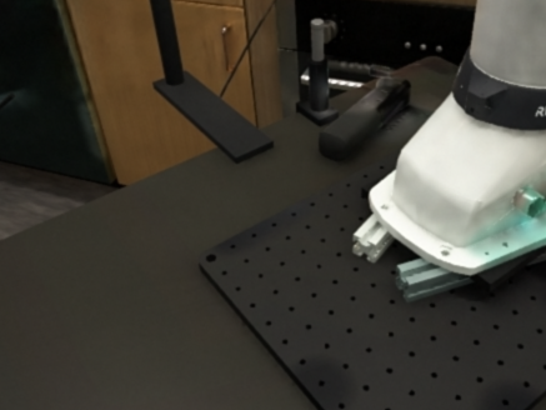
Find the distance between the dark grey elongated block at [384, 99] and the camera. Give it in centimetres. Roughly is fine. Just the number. 79
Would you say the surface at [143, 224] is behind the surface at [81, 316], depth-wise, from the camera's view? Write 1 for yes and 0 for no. 1
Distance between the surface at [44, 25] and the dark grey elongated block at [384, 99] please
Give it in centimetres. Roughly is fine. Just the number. 102
